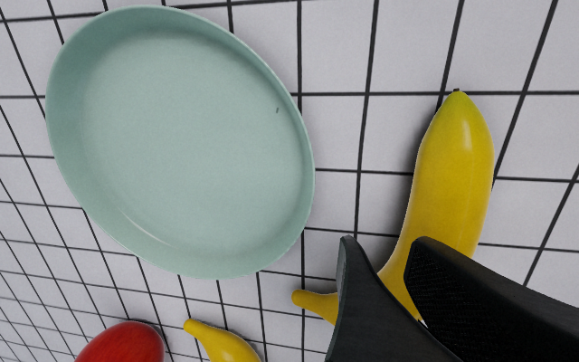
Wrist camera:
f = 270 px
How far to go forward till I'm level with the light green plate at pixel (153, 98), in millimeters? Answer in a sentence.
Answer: Along the tool axis, the light green plate at pixel (153, 98) sits beyond the tool tip by 93 millimeters.
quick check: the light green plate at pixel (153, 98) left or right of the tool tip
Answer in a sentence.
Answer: To reach the light green plate at pixel (153, 98), the hand has to go left.
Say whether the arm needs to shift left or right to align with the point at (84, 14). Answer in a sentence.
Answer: Measured against the claw, the point at (84, 14) lies left.
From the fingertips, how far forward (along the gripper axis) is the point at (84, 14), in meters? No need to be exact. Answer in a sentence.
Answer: Looking down the gripper's axis, the fingertips are behind the point at (84, 14) by 0.10 meters.
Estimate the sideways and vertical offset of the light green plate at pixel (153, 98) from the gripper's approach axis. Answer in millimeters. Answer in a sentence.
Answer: To center the light green plate at pixel (153, 98) on the tool axis, the gripper moves 121 millimeters left and 61 millimeters up.
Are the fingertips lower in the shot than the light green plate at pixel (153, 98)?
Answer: Yes.
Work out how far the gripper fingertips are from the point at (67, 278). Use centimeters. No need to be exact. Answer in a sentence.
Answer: The point at (67, 278) sits 34 centimeters from the gripper's fingertips.
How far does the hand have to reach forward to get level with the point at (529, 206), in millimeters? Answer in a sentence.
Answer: In the gripper's forward direction, the gap from the tips to the point at (529, 206) measures 44 millimeters.
